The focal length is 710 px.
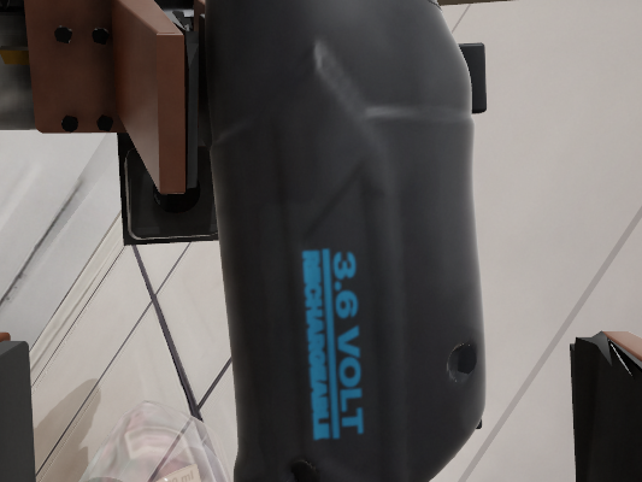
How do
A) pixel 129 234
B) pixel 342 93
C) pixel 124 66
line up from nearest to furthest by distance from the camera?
pixel 342 93, pixel 124 66, pixel 129 234

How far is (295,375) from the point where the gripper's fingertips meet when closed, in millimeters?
18

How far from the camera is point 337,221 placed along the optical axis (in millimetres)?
108

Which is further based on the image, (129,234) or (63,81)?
(129,234)

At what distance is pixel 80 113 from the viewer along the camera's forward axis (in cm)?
17.1

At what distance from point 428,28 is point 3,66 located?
114 millimetres

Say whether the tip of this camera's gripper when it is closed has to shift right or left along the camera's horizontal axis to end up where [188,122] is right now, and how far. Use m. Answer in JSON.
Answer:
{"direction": "left", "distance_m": 0.020}

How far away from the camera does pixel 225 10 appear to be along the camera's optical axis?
11.2 cm

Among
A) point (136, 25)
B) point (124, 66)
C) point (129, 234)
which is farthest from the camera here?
point (129, 234)

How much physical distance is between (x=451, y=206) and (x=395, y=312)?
0.77 inches

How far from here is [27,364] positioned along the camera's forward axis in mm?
93

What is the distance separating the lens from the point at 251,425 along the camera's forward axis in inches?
4.76

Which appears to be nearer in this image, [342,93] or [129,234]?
[342,93]

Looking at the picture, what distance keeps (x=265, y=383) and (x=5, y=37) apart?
113 mm

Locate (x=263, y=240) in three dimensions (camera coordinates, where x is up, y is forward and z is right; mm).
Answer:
(0, 111, -9)

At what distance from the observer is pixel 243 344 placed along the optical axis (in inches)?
4.67

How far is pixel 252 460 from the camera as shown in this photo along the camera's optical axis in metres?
0.12

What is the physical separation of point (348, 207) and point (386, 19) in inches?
1.16

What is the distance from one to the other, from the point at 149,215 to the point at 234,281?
0.07 m

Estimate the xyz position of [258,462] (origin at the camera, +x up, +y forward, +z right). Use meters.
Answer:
(-0.037, 0.121, -0.011)

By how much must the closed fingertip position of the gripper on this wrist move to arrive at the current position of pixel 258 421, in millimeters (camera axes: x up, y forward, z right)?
(-5, 24, -8)

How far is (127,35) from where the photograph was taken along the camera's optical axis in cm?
14.2

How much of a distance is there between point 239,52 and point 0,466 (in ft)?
0.22

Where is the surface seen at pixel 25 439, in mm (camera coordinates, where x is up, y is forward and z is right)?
(-26, 93, -38)

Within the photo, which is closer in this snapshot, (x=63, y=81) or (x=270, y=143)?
(x=270, y=143)

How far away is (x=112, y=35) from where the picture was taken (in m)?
0.17
